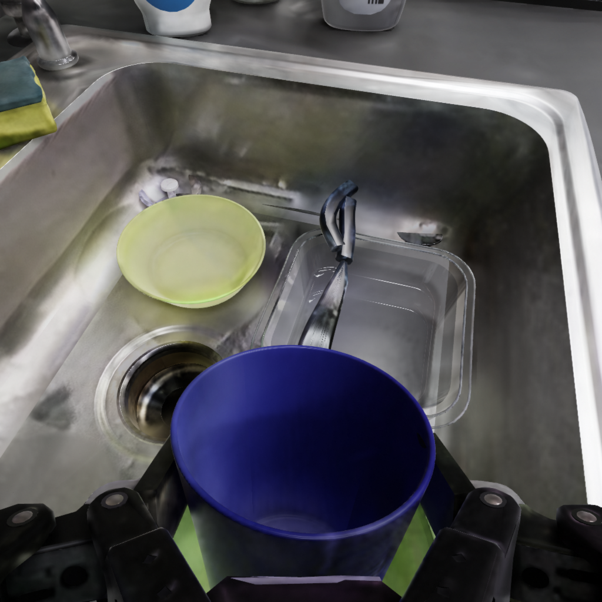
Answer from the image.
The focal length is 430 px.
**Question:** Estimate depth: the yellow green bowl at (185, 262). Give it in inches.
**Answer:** 16.0

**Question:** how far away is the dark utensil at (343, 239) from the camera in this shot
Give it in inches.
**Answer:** 13.4

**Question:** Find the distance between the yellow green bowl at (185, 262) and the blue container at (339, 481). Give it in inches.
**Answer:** 10.8

